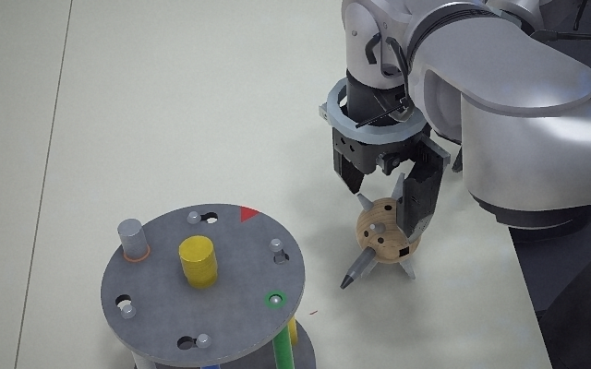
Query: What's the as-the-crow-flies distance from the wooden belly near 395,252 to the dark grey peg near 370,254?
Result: 0.019 m
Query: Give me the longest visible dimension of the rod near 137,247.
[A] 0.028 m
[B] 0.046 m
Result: A
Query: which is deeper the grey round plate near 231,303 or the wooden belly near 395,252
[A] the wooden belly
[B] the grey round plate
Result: A
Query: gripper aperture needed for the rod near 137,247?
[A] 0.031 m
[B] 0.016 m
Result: B
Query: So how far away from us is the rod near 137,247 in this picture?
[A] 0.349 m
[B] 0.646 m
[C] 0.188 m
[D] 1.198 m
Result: B
